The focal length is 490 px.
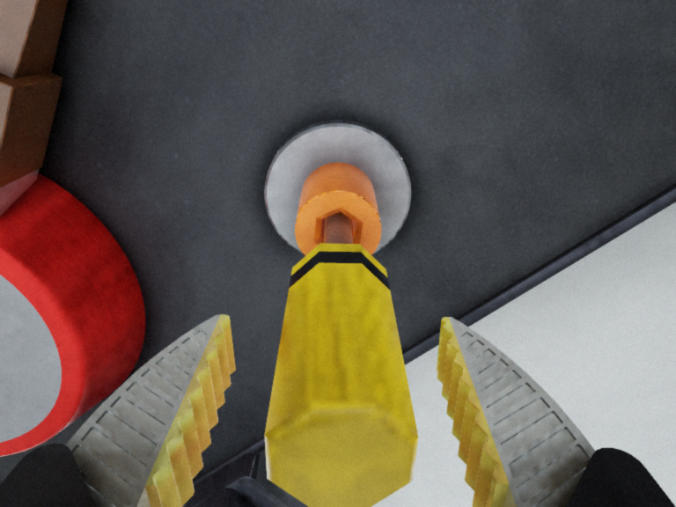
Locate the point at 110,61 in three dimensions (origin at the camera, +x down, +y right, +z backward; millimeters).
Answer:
(-68, -80, -173)

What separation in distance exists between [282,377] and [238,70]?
4.99 inches

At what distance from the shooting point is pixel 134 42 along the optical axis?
170 millimetres

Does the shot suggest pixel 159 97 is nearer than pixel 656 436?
Yes

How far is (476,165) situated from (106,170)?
14.3 centimetres

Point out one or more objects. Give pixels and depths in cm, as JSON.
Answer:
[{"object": "holder", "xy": [303, 172], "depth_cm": 18.2}, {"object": "screwdriver", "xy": [326, 381], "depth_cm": 7.7}]

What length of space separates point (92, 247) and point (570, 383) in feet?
0.798

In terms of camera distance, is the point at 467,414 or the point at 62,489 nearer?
the point at 62,489

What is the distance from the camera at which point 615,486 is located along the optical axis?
0.213 ft

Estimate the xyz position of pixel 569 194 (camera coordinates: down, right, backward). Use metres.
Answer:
(-0.023, 0.093, -0.196)

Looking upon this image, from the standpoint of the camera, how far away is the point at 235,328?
22.4cm

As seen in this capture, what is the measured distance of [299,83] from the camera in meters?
0.176

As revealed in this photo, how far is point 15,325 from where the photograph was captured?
0.585 ft

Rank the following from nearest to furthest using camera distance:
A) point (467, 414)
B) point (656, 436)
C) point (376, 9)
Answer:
point (467, 414) < point (376, 9) < point (656, 436)

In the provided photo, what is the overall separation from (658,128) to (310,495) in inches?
7.24

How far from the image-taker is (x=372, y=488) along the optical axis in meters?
0.080

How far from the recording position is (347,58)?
173mm

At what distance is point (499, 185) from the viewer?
0.636ft
